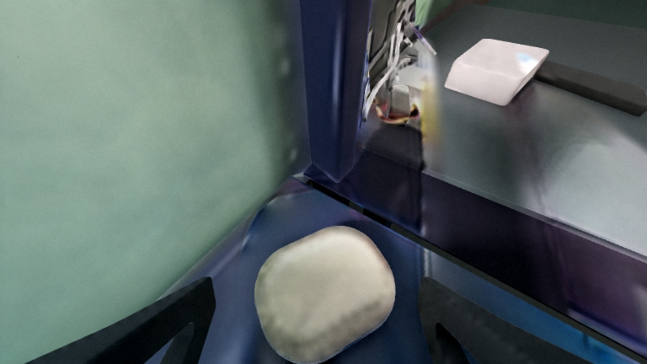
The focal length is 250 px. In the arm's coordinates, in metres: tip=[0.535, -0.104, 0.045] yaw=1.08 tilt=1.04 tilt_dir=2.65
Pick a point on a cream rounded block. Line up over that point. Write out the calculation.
Cream rounded block: pixel (355, 283)
Spot straight below the gripper: (317, 296)
Gap right in the image ≈ 0.016 m
Gap up in the image ≈ 0.005 m
Image right, in the arm's axes = (cos(yaw), sin(yaw)) = (cos(1.08), sin(1.08)) = (0.471, 0.882)
Image up, in the arm's axes = (-sin(yaw), cos(yaw)) = (-0.882, 0.471)
Move = gap right × image right + gap up × image up = 0.016 × (0.471, 0.882) + 0.005 × (-0.882, 0.471) = (0.003, 0.016) m
Goal = tip + move = (0.535, -0.104) + (0.003, 0.016) = (0.538, -0.088) m
Length of the move = √(0.003² + 0.016²) = 0.016 m
Lined up already (within 0.02 m)? 0.016 < 0.02, so yes
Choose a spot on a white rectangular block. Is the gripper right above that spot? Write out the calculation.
White rectangular block: pixel (510, 68)
Spot straight below the gripper: (317, 296)
Gap right in the image ≈ 0.166 m
Gap up in the image ≈ 0.186 m
Image right, in the arm's axes = (cos(yaw), sin(yaw)) = (cos(1.08), sin(1.08)) = (0.471, 0.882)
Image up, in the arm's axes = (-sin(yaw), cos(yaw)) = (-0.882, 0.471)
Move = gap right × image right + gap up × image up = 0.166 × (0.471, 0.882) + 0.186 × (-0.882, 0.471) = (-0.086, 0.234) m
Goal = tip + move = (0.535, -0.104) + (-0.086, 0.234) = (0.449, 0.130) m
Length of the move = √((-0.086)² + 0.234²) = 0.249 m
Lined up (within 0.02 m)? 0.249 ≥ 0.02, so no
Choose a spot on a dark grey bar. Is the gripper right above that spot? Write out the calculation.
Dark grey bar: pixel (629, 97)
Spot straight below the gripper: (317, 296)
Gap right in the image ≈ 0.270 m
Gap up in the image ≈ 0.166 m
Image right, in the arm's axes = (cos(yaw), sin(yaw)) = (cos(1.08), sin(1.08)) = (0.471, 0.882)
Image up, in the arm's axes = (-sin(yaw), cos(yaw)) = (-0.882, 0.471)
Move = gap right × image right + gap up × image up = 0.270 × (0.471, 0.882) + 0.166 × (-0.882, 0.471) = (-0.019, 0.316) m
Goal = tip + move = (0.535, -0.104) + (-0.019, 0.316) = (0.516, 0.212) m
Length of the move = √((-0.019)² + 0.316²) = 0.317 m
Lined up (within 0.02 m)? 0.317 ≥ 0.02, so no
